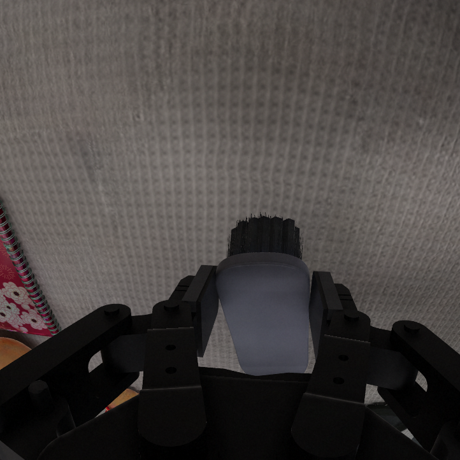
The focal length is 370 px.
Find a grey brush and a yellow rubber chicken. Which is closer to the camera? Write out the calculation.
Grey brush: at (246, 288), depth: about 15.0 cm
Yellow rubber chicken: at (9, 349), depth: about 40.1 cm
Comparison: 15.0 < 40.1
Closer to the camera: grey brush
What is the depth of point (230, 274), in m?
0.144
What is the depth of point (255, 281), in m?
0.146
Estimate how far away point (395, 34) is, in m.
0.175
